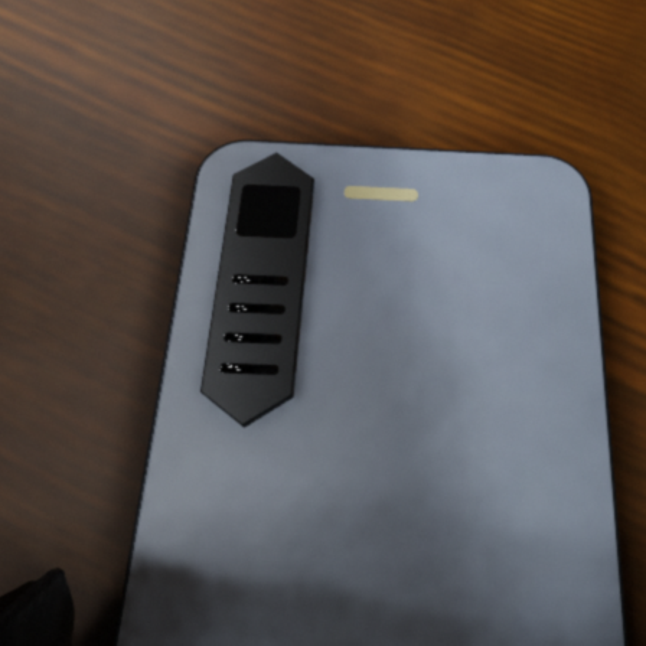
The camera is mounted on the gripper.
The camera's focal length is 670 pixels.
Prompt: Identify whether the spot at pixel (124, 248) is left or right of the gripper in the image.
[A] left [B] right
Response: A

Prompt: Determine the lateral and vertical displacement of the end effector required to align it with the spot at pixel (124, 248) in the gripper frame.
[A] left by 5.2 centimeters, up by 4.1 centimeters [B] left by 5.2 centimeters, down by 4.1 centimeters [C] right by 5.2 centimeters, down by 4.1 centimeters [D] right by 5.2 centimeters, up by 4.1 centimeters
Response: A

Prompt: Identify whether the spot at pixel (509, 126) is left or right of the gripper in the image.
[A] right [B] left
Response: A

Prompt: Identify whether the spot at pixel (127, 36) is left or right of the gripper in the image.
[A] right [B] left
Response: B

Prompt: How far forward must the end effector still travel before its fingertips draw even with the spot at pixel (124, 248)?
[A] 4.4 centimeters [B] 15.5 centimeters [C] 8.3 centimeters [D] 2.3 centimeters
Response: A

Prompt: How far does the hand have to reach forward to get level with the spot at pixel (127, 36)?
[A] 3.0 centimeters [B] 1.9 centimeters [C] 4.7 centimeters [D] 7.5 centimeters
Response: D

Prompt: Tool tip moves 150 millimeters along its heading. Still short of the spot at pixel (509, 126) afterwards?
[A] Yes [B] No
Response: B

